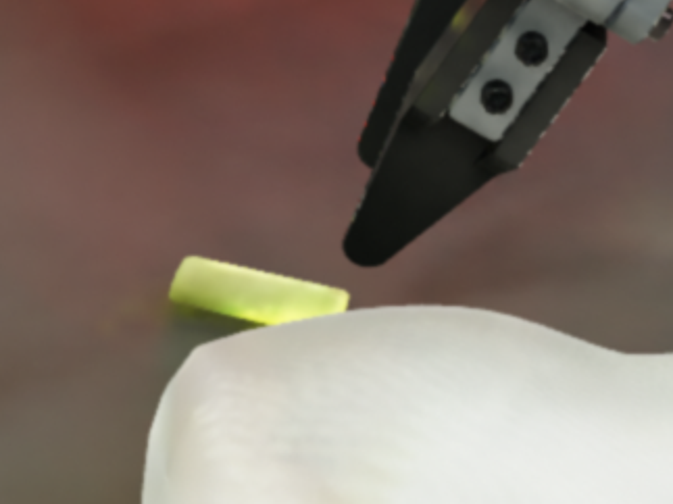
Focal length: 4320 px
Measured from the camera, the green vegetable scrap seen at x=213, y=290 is 28.9 inches away.
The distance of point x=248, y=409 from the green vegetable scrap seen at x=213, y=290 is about 4.7 inches.
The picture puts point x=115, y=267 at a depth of 29.3 inches.
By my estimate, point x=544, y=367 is 25.1 inches from the camera.
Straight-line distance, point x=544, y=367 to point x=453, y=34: 2.8 inches.
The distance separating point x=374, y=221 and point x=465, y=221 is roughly 3.3 inches.
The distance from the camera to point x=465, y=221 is 31.0 inches.
